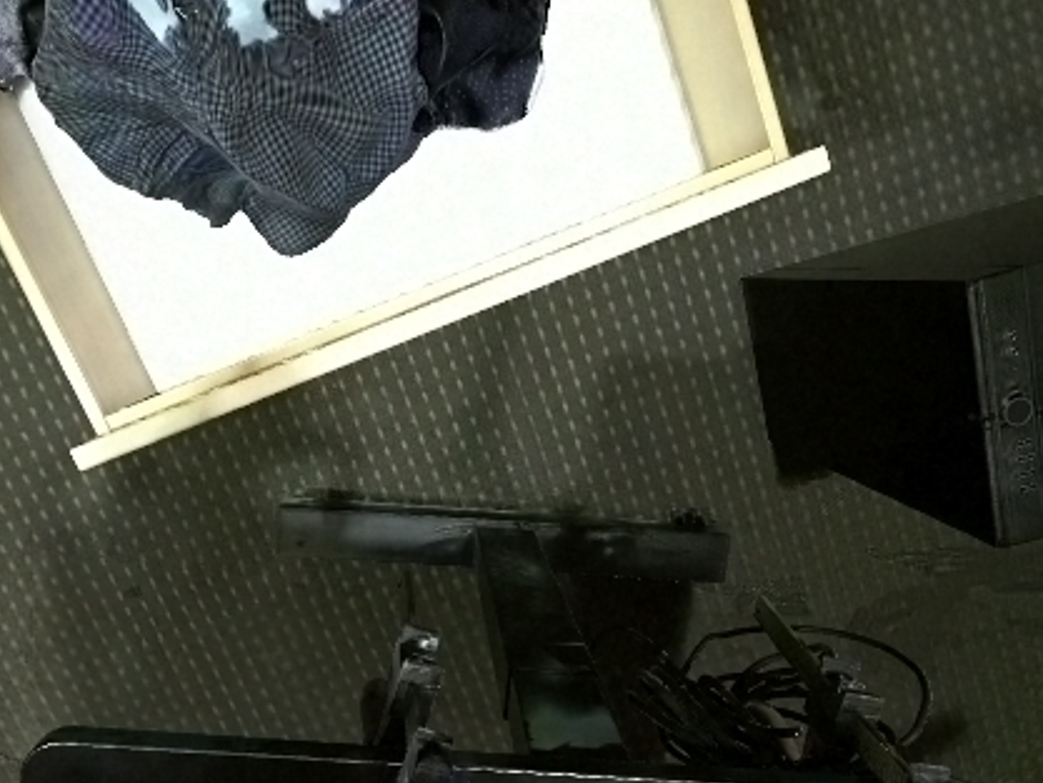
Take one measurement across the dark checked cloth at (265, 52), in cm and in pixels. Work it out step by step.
True span ~ 28.4 cm
Endpoints: (37, 93), (417, 26)
Span in the image = sqrt((417 - 37)**2 + (93 - 26)**2) = 386 px
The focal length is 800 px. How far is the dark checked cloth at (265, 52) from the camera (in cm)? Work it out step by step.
Depth = focal length * true span / span in the image = 800 * 28.4 / 386 = 58.9 cm
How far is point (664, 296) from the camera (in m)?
1.089
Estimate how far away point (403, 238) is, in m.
0.763
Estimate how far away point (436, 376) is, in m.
1.103
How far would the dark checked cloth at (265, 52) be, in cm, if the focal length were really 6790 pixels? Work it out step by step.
Depth = focal length * true span / span in the image = 6790 * 28.4 / 386 = 499.6 cm
